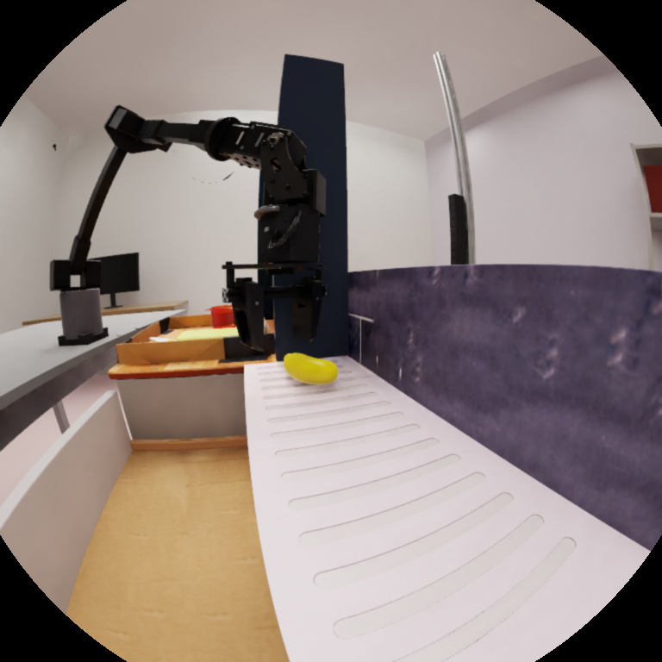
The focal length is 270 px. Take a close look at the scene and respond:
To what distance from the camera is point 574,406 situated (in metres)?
0.075

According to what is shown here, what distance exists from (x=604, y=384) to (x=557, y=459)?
0.041 meters

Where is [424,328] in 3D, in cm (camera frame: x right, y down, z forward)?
(6.5, -0.2, 17.9)

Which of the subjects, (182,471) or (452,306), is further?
(182,471)

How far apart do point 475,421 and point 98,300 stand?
1.765ft

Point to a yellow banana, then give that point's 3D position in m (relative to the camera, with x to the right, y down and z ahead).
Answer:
[306,374], at (-0.020, 0.036, 0.217)

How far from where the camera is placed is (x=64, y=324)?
11.31 inches

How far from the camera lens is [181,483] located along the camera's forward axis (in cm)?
21.2

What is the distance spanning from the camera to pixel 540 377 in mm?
94

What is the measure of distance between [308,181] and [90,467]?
0.309 m

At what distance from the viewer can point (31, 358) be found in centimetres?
21.3

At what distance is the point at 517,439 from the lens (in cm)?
10.3

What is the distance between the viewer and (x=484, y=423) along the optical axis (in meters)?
0.126

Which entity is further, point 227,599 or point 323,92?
point 323,92

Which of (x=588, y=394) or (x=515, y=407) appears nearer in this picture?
(x=588, y=394)

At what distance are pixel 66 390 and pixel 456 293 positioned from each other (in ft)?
1.600

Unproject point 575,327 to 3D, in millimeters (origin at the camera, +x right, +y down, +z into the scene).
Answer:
(98, -1, 76)

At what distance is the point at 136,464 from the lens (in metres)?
0.223
